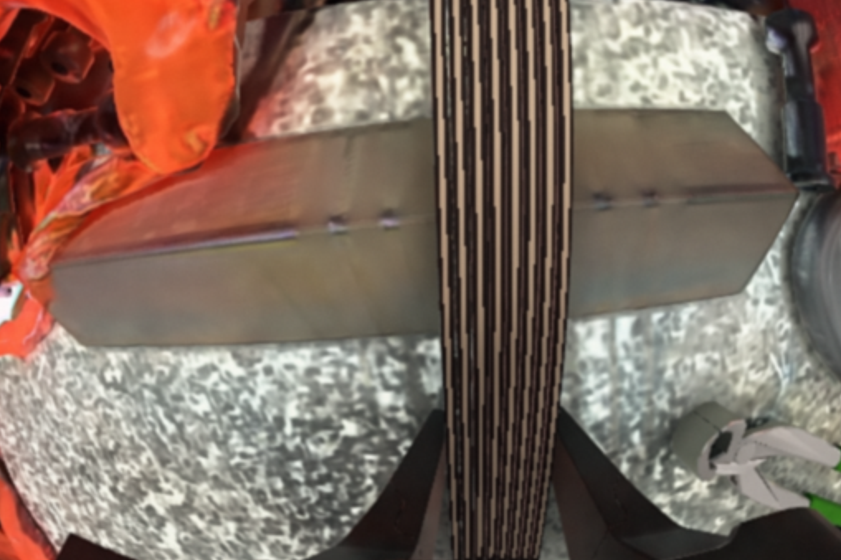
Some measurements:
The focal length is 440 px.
Identify whether pixel (364, 301) is left or right of the gripper in the image. Answer: left
Which way and how far, on each of its three axes, should the hand travel to reach pixel (417, 263)? I need it in meters. A rough figure will do. Use signs: + is left and up and forward. Answer: +0.02, +0.05, +0.01
What advance is still needed to bring the fingertips level with pixel (364, 301)? I need it in meters. A rough figure will do. Answer: 0.01
how far up or down should you move the gripper, in its own frame, to line up on pixel (364, 301)? I need it in meters. A rough figure will do. Count up as positive. Answer: +0.04
